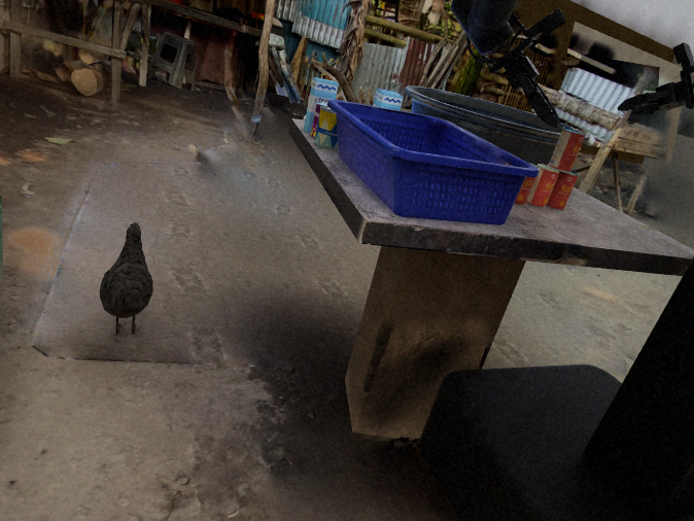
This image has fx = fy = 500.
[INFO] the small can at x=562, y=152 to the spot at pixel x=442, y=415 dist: 66.8 centimetres.
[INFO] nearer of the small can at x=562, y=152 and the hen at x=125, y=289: The small can.
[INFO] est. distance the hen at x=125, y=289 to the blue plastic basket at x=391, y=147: 88.6 centimetres.
